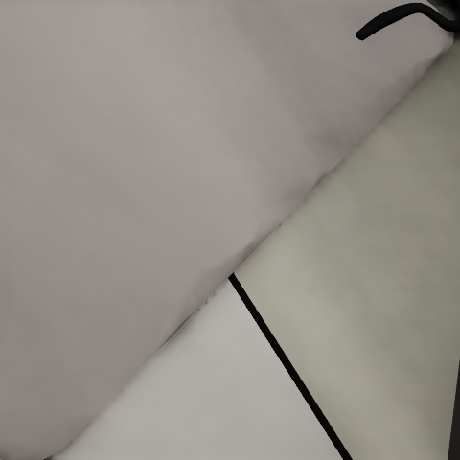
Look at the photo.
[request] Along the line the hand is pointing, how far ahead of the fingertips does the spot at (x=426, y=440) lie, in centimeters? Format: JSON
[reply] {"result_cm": 3.8}
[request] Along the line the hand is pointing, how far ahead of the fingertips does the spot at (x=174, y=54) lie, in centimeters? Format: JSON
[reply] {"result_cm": 8.0}
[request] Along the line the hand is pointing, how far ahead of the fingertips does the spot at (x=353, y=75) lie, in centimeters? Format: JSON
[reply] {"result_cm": 8.6}
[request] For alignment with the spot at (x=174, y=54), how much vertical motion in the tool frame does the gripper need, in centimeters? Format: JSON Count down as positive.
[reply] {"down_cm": -6.0}
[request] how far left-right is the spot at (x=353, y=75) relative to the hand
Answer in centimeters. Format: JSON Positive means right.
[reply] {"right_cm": 5.0}
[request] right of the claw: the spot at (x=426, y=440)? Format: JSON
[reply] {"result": true}
